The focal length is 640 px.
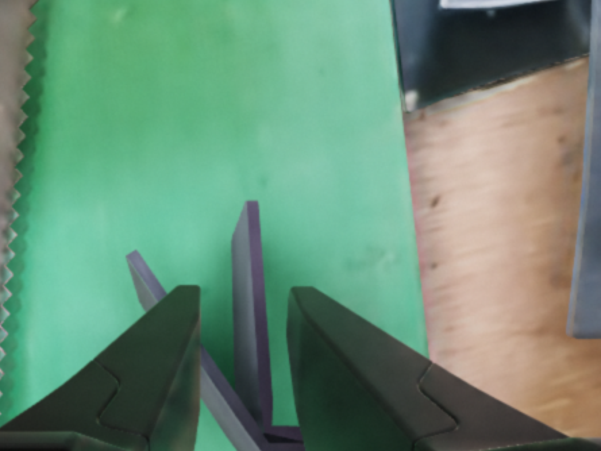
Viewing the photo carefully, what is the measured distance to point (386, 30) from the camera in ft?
0.532

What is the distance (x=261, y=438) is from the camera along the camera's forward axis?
0.116 meters

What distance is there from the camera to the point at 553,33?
0.178 metres

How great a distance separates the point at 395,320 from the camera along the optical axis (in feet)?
0.528

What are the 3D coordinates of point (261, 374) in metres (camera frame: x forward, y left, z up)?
(0.118, 0.008, -0.028)

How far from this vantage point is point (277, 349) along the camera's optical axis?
155 mm

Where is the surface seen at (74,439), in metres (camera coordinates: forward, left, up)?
(0.036, 0.013, -0.013)

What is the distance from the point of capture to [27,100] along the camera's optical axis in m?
0.145

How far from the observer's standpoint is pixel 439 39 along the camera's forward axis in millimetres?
169

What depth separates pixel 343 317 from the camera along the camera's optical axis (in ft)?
0.309

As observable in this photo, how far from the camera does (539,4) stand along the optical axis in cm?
17.9
